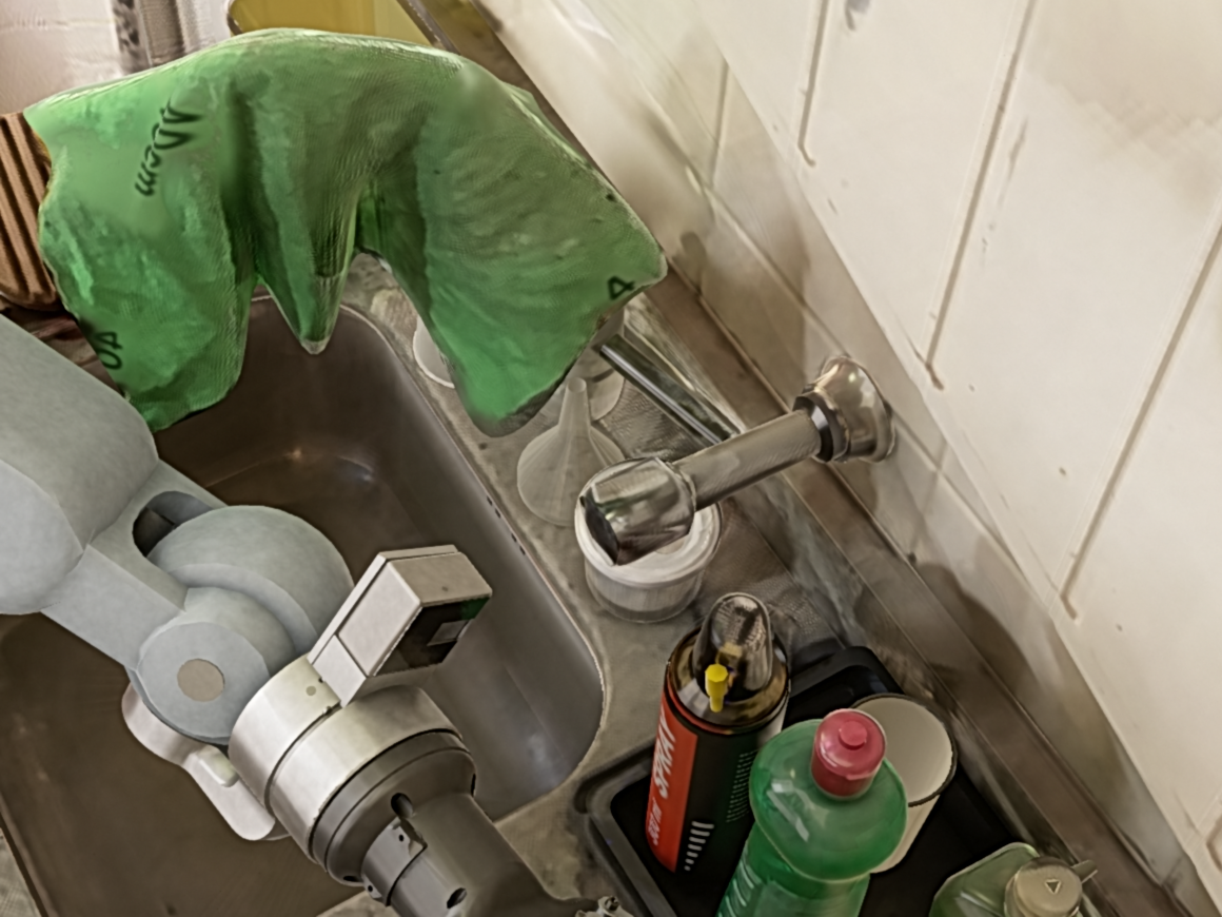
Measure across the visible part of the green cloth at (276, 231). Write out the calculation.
Actual size ≈ 28.8 cm
Edge pixels: (36, 228), (652, 236)
Size in the image = √((652 - 36)² + (236 - 228)²) = 616 px
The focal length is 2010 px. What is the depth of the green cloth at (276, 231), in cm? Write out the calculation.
Distance = focal length · actual size / size in the image = 2010 · 28.8 / 616 = 94.0 cm
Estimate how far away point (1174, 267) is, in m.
0.66
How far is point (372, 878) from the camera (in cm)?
75.5
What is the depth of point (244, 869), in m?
1.25
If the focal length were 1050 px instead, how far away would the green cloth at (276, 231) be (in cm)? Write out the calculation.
Distance = focal length · actual size / size in the image = 1050 · 28.8 / 616 = 49.1 cm
